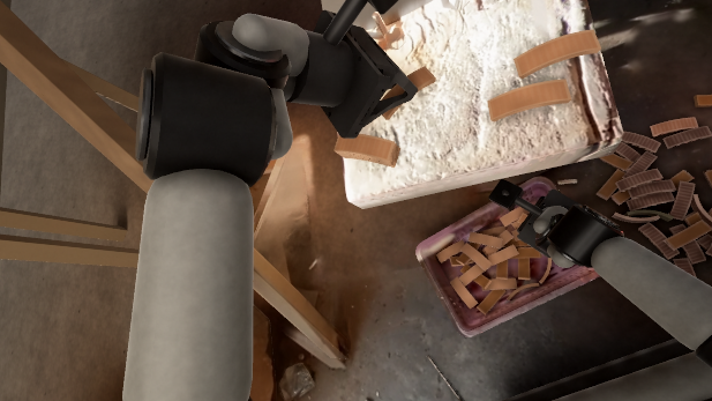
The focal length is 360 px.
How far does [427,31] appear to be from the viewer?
40.1cm

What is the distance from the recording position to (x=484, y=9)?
1.241 ft

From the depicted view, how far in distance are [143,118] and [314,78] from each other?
14.3 cm

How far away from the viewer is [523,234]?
2.016ft

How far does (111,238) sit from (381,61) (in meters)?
1.341

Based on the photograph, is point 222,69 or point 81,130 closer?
point 222,69

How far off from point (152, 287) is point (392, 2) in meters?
0.241

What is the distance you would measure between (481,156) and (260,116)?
0.773 feet

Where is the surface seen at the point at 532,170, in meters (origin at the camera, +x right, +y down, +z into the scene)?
(0.174, -0.029, 0.353)

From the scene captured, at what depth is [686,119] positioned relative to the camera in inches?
26.15

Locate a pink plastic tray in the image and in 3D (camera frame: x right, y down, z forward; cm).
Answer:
[463,319], at (21.8, 24.1, 72.5)

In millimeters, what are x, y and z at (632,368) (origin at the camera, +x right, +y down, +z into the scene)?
(419, 253, 543)

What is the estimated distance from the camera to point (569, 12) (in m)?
0.340

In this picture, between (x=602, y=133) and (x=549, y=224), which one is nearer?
(x=602, y=133)

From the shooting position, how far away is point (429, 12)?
40.6 cm

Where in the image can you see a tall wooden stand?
(35, 57)

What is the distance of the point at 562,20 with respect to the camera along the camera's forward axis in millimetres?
341

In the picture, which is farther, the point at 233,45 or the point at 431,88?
the point at 431,88

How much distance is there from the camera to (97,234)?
1221 mm
